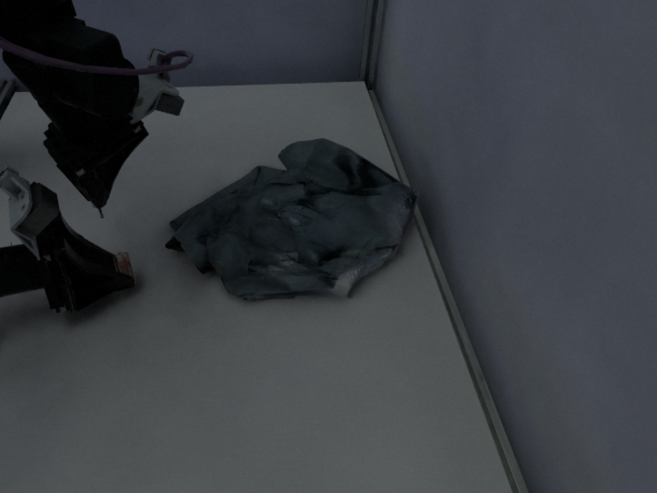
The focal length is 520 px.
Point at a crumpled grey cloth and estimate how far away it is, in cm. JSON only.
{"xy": [326, 184], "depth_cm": 75.2}
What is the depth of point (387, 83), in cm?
104.5
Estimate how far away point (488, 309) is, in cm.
64.0
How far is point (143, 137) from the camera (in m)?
0.59
